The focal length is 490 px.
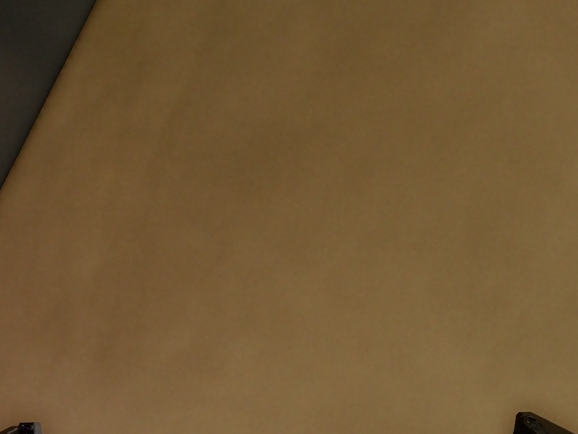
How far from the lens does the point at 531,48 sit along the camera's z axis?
0.118 metres

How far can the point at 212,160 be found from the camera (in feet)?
0.379

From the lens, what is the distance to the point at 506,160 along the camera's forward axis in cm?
11.4

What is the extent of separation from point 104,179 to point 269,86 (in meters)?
0.045

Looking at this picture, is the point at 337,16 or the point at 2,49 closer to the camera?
the point at 2,49

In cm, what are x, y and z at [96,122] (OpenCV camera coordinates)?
(-4.6, -2.2, 11.7)

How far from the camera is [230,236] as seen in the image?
11.3 centimetres

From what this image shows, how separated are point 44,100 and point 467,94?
0.102m

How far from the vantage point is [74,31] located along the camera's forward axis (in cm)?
11.9

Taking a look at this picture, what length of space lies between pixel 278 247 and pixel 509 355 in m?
0.056

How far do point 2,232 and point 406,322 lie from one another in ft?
0.310

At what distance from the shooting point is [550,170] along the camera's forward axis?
113 mm

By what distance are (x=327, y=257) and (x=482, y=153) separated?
0.145 feet

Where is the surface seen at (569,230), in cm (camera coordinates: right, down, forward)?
(6.4, 0.3, 11.1)

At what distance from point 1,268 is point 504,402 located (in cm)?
11.6

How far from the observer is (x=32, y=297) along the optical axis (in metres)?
0.112

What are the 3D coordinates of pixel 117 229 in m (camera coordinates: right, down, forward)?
(-0.040, 0.003, 0.114)

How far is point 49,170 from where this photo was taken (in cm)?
11.6

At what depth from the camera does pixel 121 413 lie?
0.108 metres
